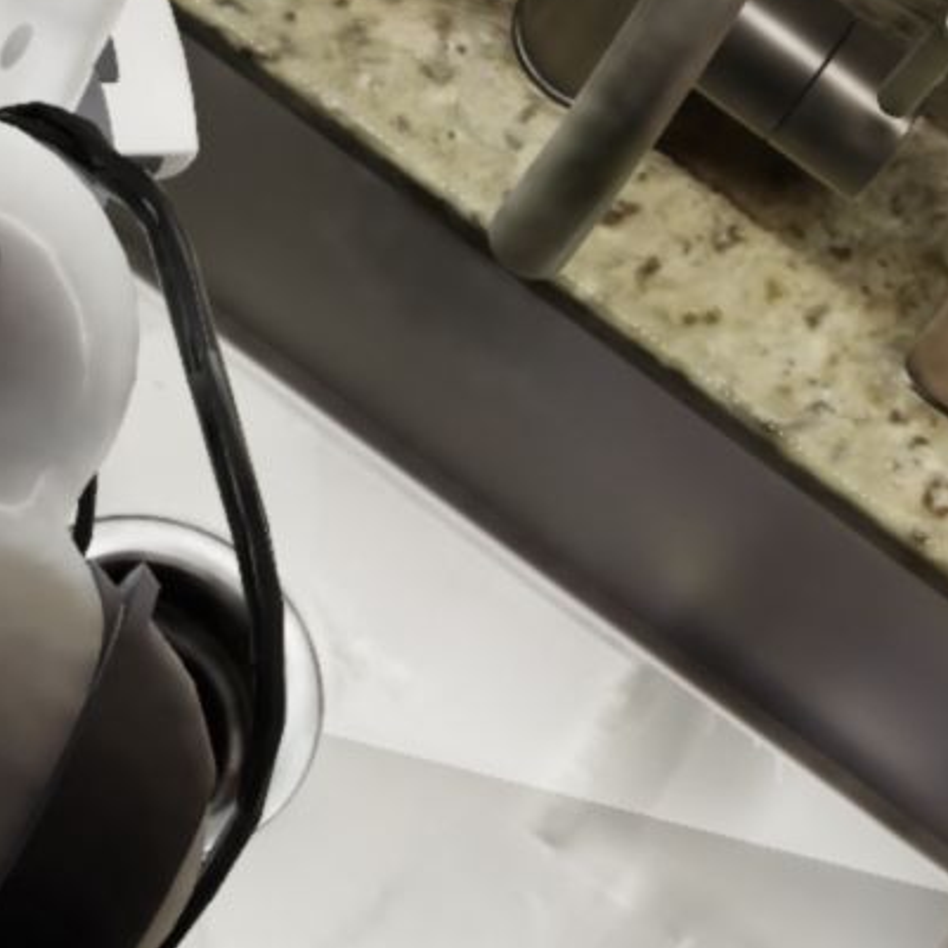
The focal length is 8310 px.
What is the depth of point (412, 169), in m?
2.53
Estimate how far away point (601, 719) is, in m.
2.66
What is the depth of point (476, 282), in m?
2.56
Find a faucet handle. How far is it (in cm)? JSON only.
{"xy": [875, 76], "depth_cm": 249.4}
